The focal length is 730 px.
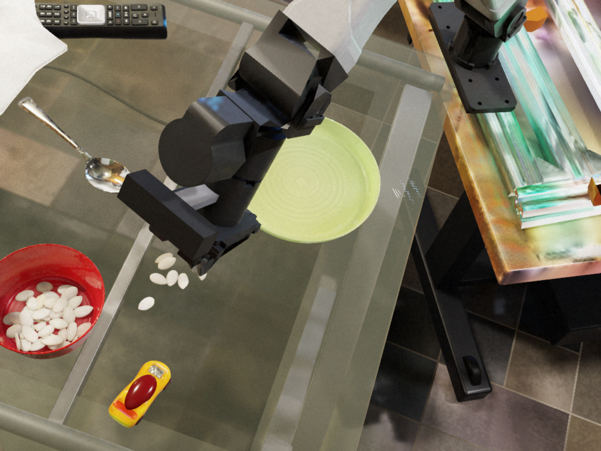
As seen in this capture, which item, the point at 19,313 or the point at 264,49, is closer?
the point at 264,49

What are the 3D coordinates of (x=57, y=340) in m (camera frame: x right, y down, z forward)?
(-0.244, 0.116, 0.734)

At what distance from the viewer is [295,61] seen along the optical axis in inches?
24.18

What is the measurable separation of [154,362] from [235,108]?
10.97 inches

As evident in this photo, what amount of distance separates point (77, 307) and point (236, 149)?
0.899ft

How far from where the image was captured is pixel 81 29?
3.062 ft

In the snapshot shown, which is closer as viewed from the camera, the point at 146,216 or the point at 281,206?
the point at 146,216

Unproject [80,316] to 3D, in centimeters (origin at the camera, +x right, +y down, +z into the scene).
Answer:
(-22.6, 9.3, 75.5)

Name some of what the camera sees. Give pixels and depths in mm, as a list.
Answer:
- black remote control [131, 17]: 950 mm
- red bowl [34, 263]: 756 mm
- silver spoon [101, 172]: 853 mm

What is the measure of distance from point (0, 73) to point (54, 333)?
34.7 centimetres

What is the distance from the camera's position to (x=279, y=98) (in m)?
0.621

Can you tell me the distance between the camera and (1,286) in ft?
2.425

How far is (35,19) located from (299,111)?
0.471 m

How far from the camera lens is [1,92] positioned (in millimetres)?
881

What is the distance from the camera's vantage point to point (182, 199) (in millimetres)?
637

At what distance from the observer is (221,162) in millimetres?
598

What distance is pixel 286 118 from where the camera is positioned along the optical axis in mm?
653

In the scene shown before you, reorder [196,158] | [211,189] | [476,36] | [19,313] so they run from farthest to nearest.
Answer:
[476,36] → [19,313] → [211,189] → [196,158]
